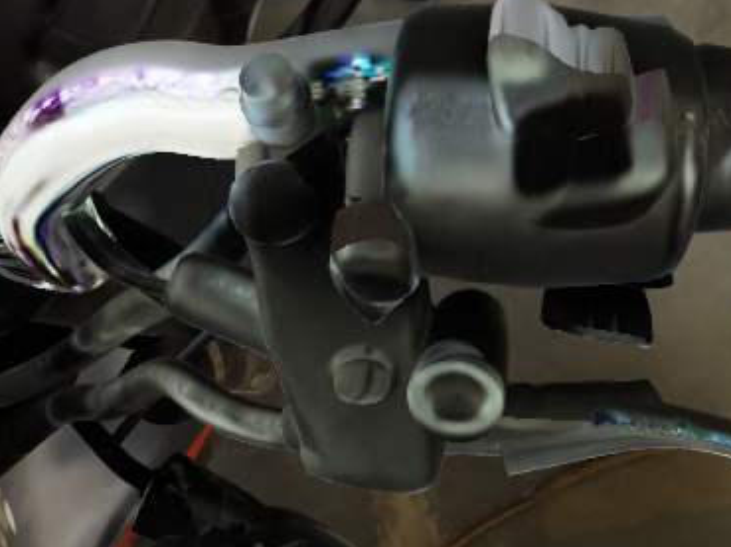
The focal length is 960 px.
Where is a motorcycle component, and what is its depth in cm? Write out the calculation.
Location: (587, 83)
Edges: (488, 66), (629, 57)
Apparent size = sqrt((629 - 488)^2 + (66 - 57)^2) = 141 px
True size: about 2.3 cm
Distance from the camera = focal length * true size / apparent size = 960 * 2.3 / 141 = 15.7 cm
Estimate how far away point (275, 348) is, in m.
0.208
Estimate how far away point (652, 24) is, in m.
0.181
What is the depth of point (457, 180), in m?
0.165
